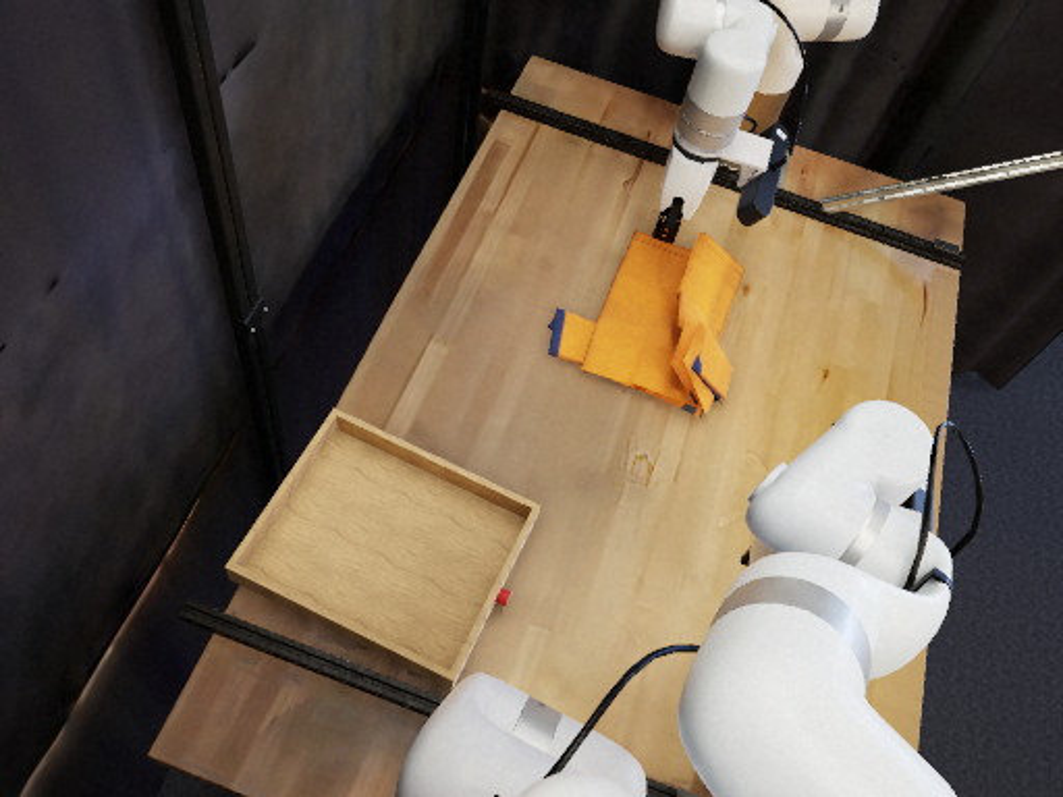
true width of the box:
29.2 cm
